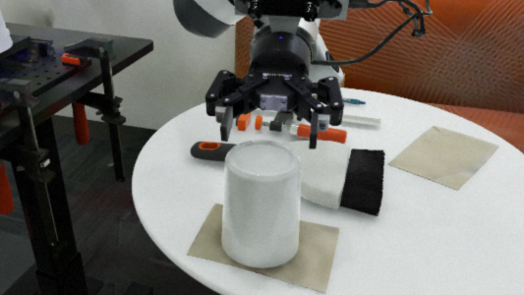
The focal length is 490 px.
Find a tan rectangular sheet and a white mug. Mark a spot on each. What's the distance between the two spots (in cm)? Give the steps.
Tan rectangular sheet: at (309, 269), depth ≈ 55.2 cm
White mug: at (258, 223), depth ≈ 52.8 cm
Difference across the image ≈ 8.2 cm
Depth difference = 55.2 - 52.8 = 2.4 cm
Distance = √(difference across the image² + depth difference²) = √(8.2² + 2.4²) = 8.5 cm
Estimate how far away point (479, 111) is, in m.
1.53
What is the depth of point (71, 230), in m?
0.99
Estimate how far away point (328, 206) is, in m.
0.65
